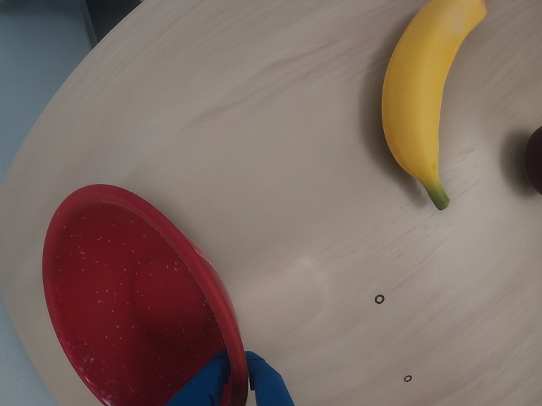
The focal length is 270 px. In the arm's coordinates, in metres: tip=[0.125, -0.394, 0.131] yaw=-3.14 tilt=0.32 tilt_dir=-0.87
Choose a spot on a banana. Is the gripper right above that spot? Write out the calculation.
Banana: pixel (430, 48)
Where the gripper would land: (286, 303)
Gap right in the image ≈ 0.092 m
Gap up in the image ≈ 0.163 m
Image right, in the arm's axes = (cos(yaw), sin(yaw)) = (cos(-3.14), sin(-3.14)) = (-1.000, -0.002)
Image up, in the arm's axes = (-sin(yaw), cos(yaw)) = (0.002, -1.000)
Move = gap right * image right + gap up * image up = 0.092 * (-1.000, -0.002) + 0.163 * (0.002, -1.000) = (-0.092, -0.163) m
Goal = tip + move = (0.125, -0.394) + (-0.092, -0.163) = (0.033, -0.557) m
Distance to move = sqrt((-0.092)^2 + (-0.163)^2) = 0.187 m
Lined up (within 0.02 m)? 0.187 >= 0.02, so no
